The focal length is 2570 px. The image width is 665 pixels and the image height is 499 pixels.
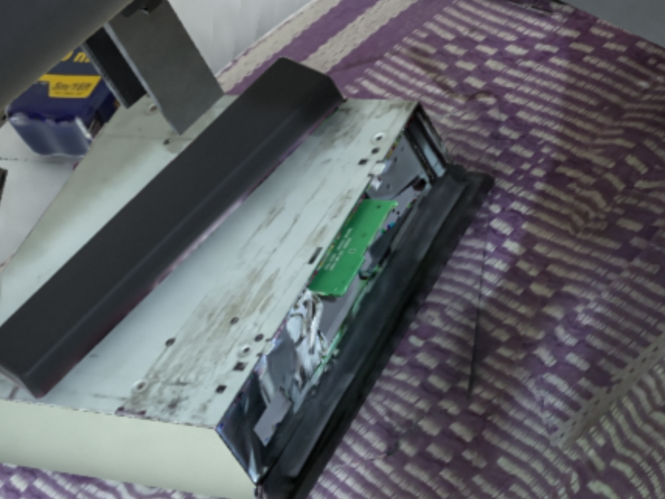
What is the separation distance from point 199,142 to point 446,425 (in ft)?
0.566

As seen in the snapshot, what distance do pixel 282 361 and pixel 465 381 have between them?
7.1cm

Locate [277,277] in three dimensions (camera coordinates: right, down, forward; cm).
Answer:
(-2.2, 1.1, 100.5)

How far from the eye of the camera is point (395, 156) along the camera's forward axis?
1.039 meters

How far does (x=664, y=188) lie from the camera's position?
1015 mm

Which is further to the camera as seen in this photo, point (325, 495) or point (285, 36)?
point (285, 36)

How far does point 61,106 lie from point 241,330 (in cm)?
24.4

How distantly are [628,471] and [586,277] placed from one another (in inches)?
3.48

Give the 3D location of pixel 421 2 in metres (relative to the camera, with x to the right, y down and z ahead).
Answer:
(0.041, -0.114, 1.181)

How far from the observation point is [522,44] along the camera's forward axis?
1.123m

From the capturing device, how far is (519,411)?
96.1 cm

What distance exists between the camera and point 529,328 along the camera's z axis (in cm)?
99.2

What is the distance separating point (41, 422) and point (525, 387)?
19.9 cm

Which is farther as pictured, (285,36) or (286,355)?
(285,36)

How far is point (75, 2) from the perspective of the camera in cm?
51.4

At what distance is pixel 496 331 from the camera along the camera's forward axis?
3.278ft

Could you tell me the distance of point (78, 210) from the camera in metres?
1.099

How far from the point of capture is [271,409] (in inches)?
39.62

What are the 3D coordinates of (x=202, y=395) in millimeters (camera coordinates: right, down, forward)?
(-49, 55, 975)

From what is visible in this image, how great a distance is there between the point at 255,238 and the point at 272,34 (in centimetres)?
21.2
